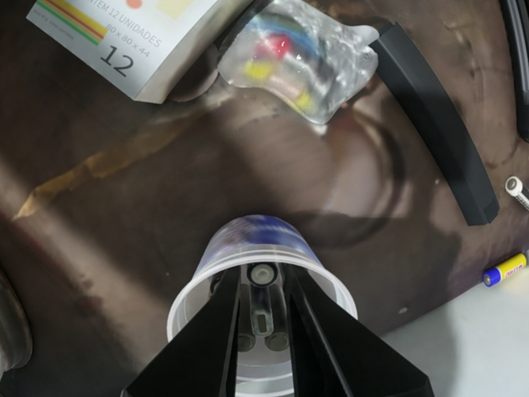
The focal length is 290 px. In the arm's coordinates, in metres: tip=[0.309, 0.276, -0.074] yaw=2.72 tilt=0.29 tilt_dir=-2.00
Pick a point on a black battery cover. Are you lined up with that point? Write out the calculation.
Black battery cover: at (410, 63)
Going straight down, the gripper lands at: (262, 261)
Offset right in the image: about 0.086 m
Offset up in the image: about 0.098 m
Image right, in the arm's axes = (cos(yaw), sin(yaw)) = (cos(2.72), sin(2.72)) = (-0.912, 0.409)
Image up, in the arm's axes = (-sin(yaw), cos(yaw)) = (-0.409, -0.912)
Move = offset right * image right + offset up * image up = 0.086 * (-0.912, 0.409) + 0.098 * (-0.409, -0.912) = (-0.119, -0.054) m
Goal = tip + move = (0.309, 0.276) + (-0.119, -0.054) = (0.190, 0.222) m
Distance to move = sqrt((-0.119)^2 + (-0.054)^2) = 0.131 m
Lined up (within 0.02 m)? 0.131 >= 0.02, so no
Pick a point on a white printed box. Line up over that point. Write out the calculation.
White printed box: at (96, 10)
Going straight down, the gripper lands at: (262, 261)
Offset right in the image: about -0.073 m
Offset up in the image: about 0.114 m
Image right, in the arm's axes = (cos(yaw), sin(yaw)) = (cos(2.72), sin(2.72)) = (-0.912, 0.409)
Image up, in the arm's axes = (-sin(yaw), cos(yaw)) = (-0.409, -0.912)
Move = offset right * image right + offset up * image up = -0.073 * (-0.912, 0.409) + 0.114 * (-0.409, -0.912) = (0.020, -0.134) m
Goal = tip + move = (0.309, 0.276) + (0.020, -0.134) = (0.329, 0.142) m
Distance to move = sqrt(0.020^2 + (-0.134)^2) = 0.135 m
Lined up to begin with (within 0.02 m)? 0.135 >= 0.02, so no
